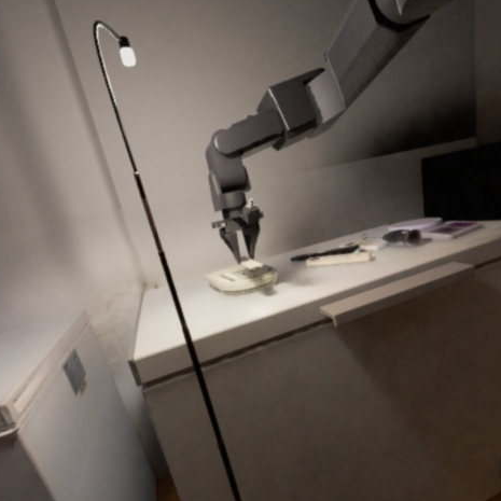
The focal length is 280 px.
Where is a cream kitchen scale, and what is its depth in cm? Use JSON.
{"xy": [242, 281], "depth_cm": 66.2}
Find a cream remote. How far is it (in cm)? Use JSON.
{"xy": [346, 260], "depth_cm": 73.7}
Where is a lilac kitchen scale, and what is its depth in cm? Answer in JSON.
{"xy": [442, 232], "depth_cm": 76.7}
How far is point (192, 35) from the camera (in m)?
1.029
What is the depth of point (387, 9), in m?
0.349
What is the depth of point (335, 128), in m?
1.267
